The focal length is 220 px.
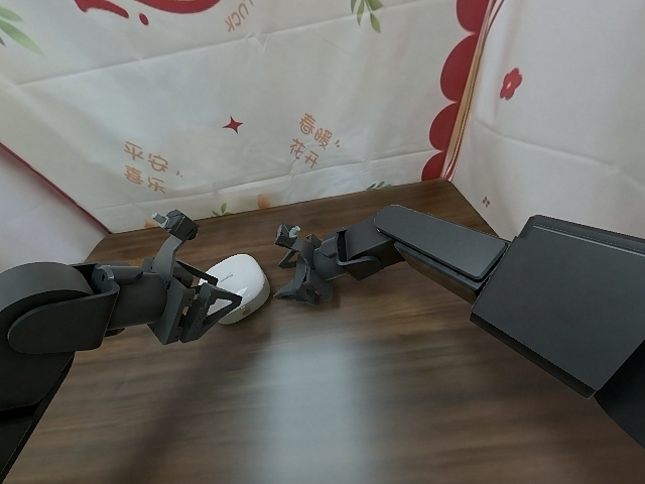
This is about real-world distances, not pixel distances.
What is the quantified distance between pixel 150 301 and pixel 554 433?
48.2 centimetres

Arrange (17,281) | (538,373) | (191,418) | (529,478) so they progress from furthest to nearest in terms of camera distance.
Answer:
(191,418) → (538,373) → (529,478) → (17,281)

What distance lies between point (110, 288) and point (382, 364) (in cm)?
34.2

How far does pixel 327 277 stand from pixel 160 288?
0.712 feet

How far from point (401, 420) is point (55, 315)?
0.371 m

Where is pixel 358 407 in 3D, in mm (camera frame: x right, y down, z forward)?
(49, 227, 296)

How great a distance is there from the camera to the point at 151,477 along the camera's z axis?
0.280 meters

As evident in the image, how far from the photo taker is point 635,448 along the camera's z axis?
0.238 m

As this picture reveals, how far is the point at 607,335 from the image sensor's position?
129 mm

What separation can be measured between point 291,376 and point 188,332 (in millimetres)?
171

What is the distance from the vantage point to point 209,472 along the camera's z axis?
0.275 metres

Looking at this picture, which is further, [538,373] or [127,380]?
[127,380]

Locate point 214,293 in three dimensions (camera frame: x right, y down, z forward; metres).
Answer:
(-0.128, 0.061, 0.256)

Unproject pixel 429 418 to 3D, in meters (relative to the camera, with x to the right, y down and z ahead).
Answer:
(0.138, 0.227, 0.278)

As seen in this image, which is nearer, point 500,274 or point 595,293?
point 595,293

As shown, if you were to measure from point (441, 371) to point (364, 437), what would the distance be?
0.137 metres

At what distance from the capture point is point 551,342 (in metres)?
0.147

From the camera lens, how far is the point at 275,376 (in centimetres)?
33.5

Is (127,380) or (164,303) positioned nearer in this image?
(164,303)

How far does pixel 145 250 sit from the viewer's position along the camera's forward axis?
57.2 centimetres

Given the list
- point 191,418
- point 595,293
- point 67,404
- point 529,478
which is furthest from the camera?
point 67,404

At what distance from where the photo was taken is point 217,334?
39.3cm

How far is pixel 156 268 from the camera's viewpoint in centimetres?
25.3
